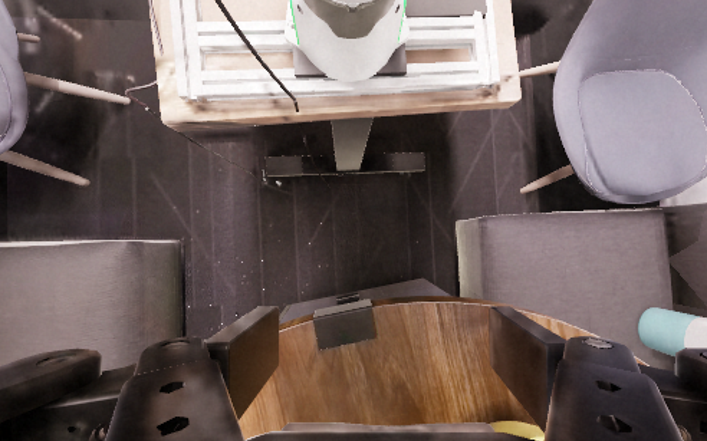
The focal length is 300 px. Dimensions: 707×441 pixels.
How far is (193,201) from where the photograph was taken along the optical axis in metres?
1.318

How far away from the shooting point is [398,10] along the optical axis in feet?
1.271

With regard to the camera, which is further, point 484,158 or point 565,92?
point 484,158

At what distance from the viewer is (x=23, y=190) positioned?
51.37 inches

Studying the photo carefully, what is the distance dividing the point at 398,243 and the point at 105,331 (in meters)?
1.003

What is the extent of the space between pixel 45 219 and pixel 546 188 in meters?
2.114

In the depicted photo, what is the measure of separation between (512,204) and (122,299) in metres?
1.482

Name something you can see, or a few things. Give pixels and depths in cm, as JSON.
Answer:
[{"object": "tumbler", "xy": [690, 332], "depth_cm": 79.9}, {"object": "chair", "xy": [661, 16], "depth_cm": 90.1}]

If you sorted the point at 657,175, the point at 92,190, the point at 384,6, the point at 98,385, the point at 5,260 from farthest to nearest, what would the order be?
1. the point at 92,190
2. the point at 657,175
3. the point at 5,260
4. the point at 384,6
5. the point at 98,385

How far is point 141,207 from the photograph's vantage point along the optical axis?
1.312 m

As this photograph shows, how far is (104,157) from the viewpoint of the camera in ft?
4.317

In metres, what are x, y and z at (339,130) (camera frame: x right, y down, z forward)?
(-0.025, -0.211, 0.716)

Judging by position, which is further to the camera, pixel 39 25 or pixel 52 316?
pixel 39 25

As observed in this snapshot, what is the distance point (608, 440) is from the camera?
0.027 meters

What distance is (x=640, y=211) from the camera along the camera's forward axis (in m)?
0.971

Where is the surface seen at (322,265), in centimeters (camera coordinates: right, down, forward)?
(-11.9, 19.1, 132.1)

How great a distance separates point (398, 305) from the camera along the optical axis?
0.846ft

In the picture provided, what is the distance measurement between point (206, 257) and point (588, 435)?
1429 mm
